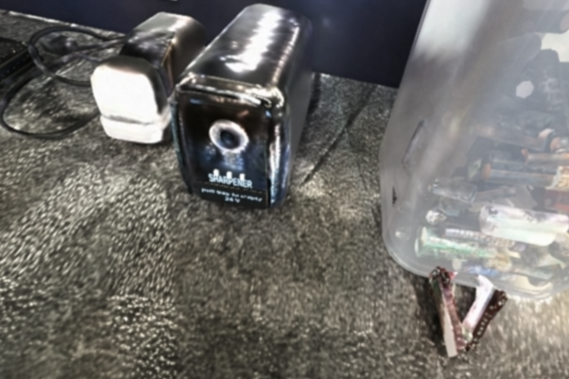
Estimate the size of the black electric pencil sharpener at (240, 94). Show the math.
Actual size ~ 17.4 cm
Edges: (217, 202), (261, 3)
Size in the image = sqrt((261 - 217)**2 + (202 - 3)**2) = 204 px
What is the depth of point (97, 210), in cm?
22.3
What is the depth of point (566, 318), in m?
0.23
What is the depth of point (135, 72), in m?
0.23
